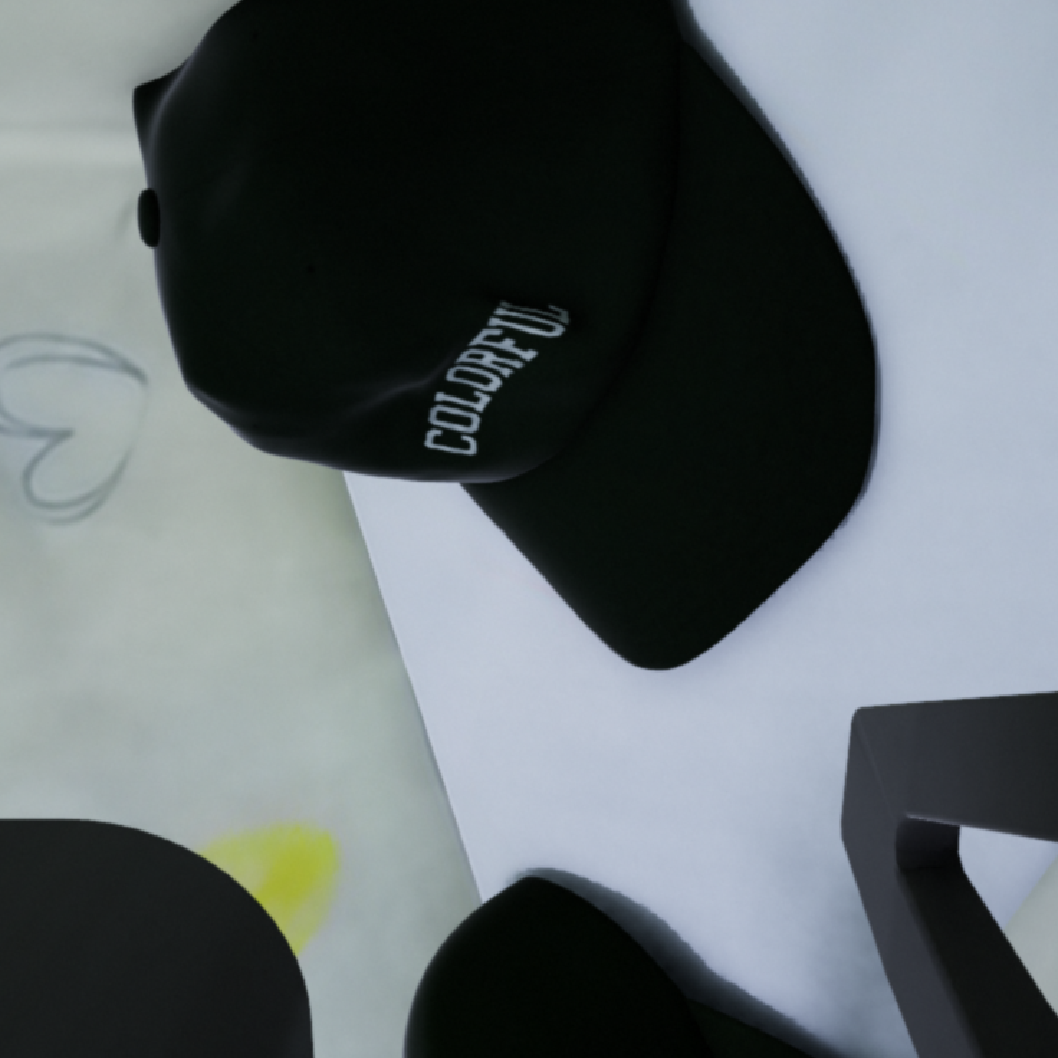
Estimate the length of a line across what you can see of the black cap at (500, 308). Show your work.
True span ~ 16.6 cm
Endpoints: (272, 454), (768, 137)
Span in the image = sqrt((768 - 272)**2 + (454 - 137)**2) = 589 px
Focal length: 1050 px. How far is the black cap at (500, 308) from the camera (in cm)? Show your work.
Distance = focal length * true span / span in the image = 1050 * 16.6 / 589 = 29.6 cm
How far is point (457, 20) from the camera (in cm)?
25.8
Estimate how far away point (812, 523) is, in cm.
30.1
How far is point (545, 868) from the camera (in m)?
0.494
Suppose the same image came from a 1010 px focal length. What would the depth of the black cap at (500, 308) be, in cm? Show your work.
Distance = focal length * true span / span in the image = 1010 * 16.6 / 589 = 28.5 cm
